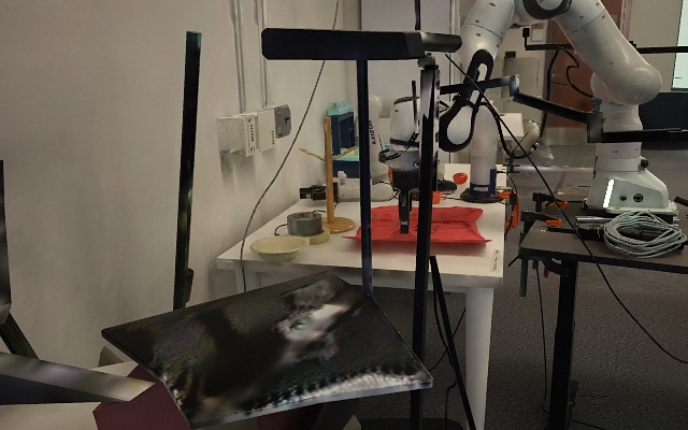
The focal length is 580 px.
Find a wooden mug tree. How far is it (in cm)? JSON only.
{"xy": [339, 224], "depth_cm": 184.3}
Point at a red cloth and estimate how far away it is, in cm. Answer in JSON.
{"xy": [445, 225], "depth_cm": 182.6}
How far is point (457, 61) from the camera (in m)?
2.836
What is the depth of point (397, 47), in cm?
77.3
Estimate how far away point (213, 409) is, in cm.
58.3
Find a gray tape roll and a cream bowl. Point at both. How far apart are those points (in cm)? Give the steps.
Gray tape roll: at (295, 226), depth ≈ 168.1 cm
Cream bowl: at (271, 248), depth ≈ 162.9 cm
Offset across the image ≈ 8.8 cm
Depth offset = 168.1 - 162.9 = 5.2 cm
Straight-line distance = √(offset across the image² + depth offset²) = √(8.8² + 5.2²) = 10.2 cm
